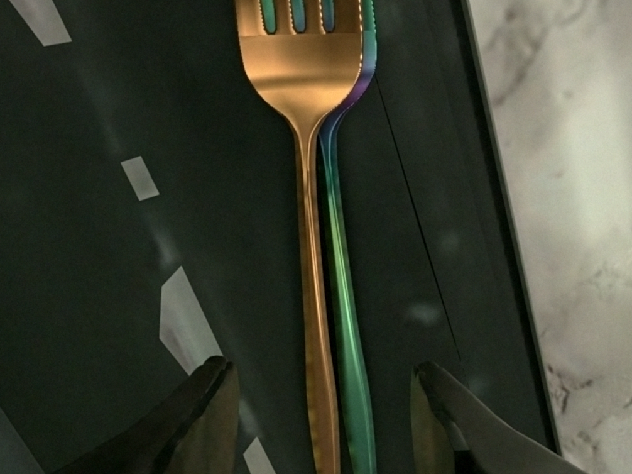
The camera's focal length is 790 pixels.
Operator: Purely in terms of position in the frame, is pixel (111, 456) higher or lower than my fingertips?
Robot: Lower
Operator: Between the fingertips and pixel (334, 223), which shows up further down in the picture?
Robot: The fingertips
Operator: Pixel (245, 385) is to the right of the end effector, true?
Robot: No
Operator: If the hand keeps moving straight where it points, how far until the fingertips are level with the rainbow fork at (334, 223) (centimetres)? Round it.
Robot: 4 centimeters
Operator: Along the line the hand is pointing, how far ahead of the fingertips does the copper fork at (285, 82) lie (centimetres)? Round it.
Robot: 6 centimeters
